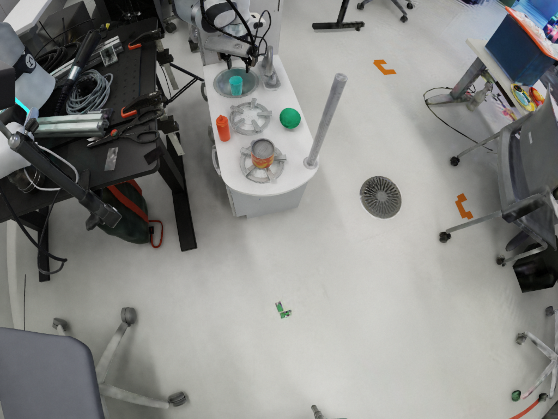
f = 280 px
**How far is the office chair at (64, 382) to the point at (135, 316)?
A. 50.5cm B. 99.6cm**
A

**how far away is the black scissors at (109, 137) from the camera in this shot
A. 72.9cm B. 51.1cm C. 104.0cm D. 148.2cm**
B

**Depth order question: does the blue box at (510, 42) come after the office chair at (64, 382) going away from the camera?
A. Yes B. No**
A

**Tell me if the point at (135, 316) is beyond 60cm from the camera.
A. No B. Yes**
B

**What distance separates the point at (271, 107) from the camera?
A. 56.6cm B. 88.0cm C. 136.8cm**
B

